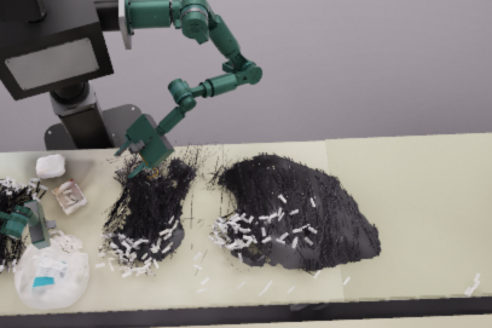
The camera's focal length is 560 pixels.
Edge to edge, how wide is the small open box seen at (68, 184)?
0.3 ft
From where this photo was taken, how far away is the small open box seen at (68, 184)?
6.9 ft
